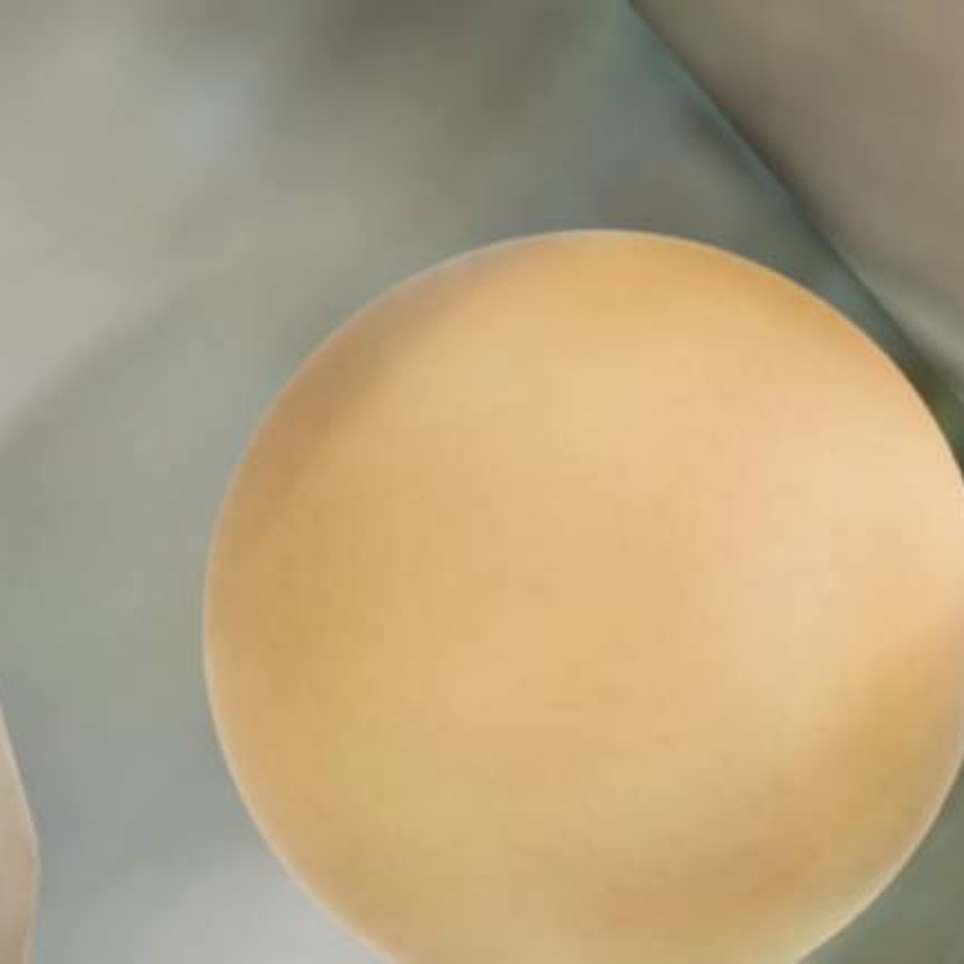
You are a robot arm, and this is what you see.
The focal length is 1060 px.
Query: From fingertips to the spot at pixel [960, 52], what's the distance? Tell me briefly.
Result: 2.3 inches from the fingertips.
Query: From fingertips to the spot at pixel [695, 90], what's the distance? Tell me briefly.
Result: 3.1 inches from the fingertips.
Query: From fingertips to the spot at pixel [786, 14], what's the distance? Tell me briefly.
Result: 2.5 inches from the fingertips.
